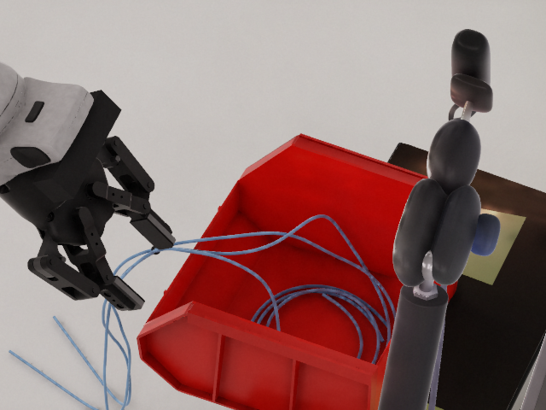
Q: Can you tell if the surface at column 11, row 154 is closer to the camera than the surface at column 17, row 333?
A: yes
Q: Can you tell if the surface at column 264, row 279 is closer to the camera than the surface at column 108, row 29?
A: yes
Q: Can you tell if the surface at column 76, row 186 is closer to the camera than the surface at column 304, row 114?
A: yes
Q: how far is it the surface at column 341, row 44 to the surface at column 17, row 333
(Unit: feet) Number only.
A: 1.8
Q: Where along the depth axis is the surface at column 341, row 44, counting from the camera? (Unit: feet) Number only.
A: 9.0
